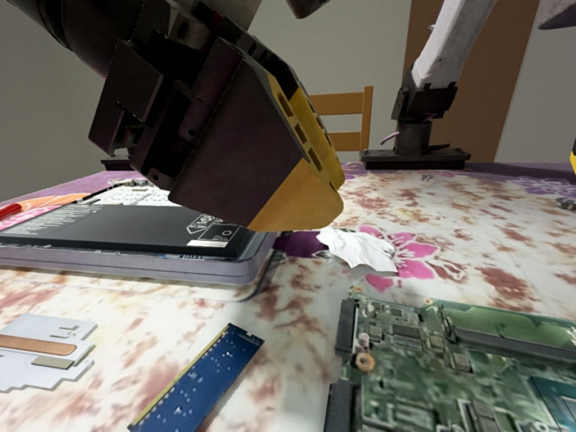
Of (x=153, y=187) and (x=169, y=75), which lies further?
(x=153, y=187)

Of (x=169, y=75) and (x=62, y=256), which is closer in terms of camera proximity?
(x=169, y=75)

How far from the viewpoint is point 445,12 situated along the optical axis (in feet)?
1.133

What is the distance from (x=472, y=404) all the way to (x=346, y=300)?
2.98 inches

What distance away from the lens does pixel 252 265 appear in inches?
8.12

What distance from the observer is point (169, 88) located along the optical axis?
90 millimetres

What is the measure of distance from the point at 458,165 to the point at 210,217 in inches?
18.56

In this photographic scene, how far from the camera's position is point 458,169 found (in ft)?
1.602

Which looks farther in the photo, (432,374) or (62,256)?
(62,256)

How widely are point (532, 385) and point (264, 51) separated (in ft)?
0.688

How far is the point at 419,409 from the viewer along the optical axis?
113mm

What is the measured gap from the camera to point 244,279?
0.207 meters

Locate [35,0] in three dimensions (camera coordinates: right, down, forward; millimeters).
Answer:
(-106, -90, 107)

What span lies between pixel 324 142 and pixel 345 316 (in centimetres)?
10.7

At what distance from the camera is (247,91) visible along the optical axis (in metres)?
0.079

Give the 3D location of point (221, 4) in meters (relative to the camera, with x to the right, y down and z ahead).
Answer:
(-0.028, -0.090, 0.109)

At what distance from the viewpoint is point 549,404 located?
11.3 cm
